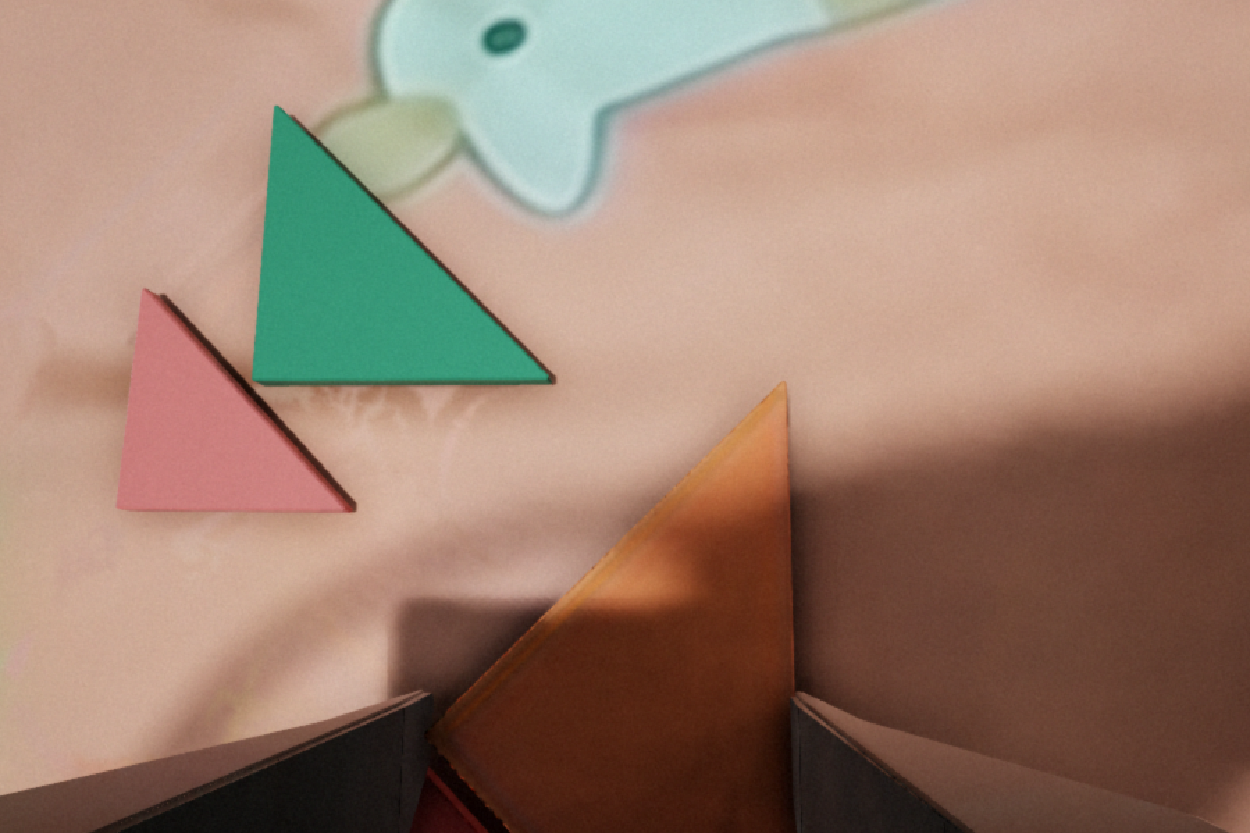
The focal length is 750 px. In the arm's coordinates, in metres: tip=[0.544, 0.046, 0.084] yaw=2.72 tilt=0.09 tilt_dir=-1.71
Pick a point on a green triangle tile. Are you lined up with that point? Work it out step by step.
Green triangle tile: at (324, 303)
Where the gripper would land: (615, 766)
Gap right in the picture ≈ -0.058 m
Gap up in the picture ≈ 0.088 m
Picture right, in the arm's axes = (cos(yaw), sin(yaw)) = (cos(2.72), sin(2.72)) = (-0.912, 0.409)
Picture up, in the arm's axes = (-sin(yaw), cos(yaw)) = (-0.409, -0.912)
Move = gap right * picture right + gap up * picture up = -0.058 * (-0.912, 0.409) + 0.088 * (-0.409, -0.912) = (0.017, -0.104) m
Target = tip + move = (0.544, 0.046) + (0.017, -0.104) = (0.561, -0.058) m
Length of the move = sqrt(0.017^2 + (-0.104)^2) = 0.105 m
Lined up (within 0.02 m)? 0.105 >= 0.02, so no
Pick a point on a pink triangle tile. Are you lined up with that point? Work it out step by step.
Pink triangle tile: at (195, 435)
Where the gripper would land: (615, 766)
Gap right in the picture ≈ -0.081 m
Gap up in the picture ≈ 0.061 m
Picture right, in the arm's axes = (cos(yaw), sin(yaw)) = (cos(2.72), sin(2.72)) = (-0.912, 0.409)
Picture up, in the arm's axes = (-sin(yaw), cos(yaw)) = (-0.409, -0.912)
Move = gap right * picture right + gap up * picture up = -0.081 * (-0.912, 0.409) + 0.061 * (-0.409, -0.912) = (0.049, -0.089) m
Target = tip + move = (0.544, 0.046) + (0.049, -0.089) = (0.593, -0.043) m
Length of the move = sqrt(0.049^2 + (-0.089)^2) = 0.102 m
Lined up (within 0.02 m)? 0.102 >= 0.02, so no
